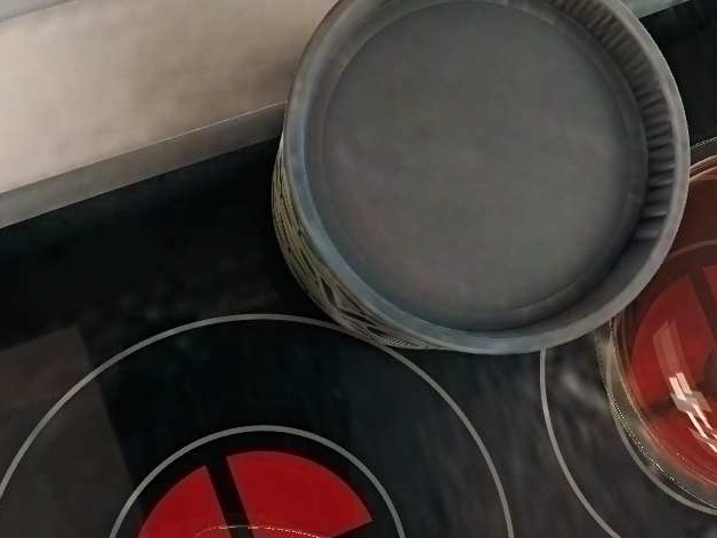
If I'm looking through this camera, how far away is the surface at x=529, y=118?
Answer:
About 14.3 cm.
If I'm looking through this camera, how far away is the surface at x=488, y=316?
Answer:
About 13.9 cm.
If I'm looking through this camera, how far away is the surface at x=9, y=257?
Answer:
About 17.3 cm.
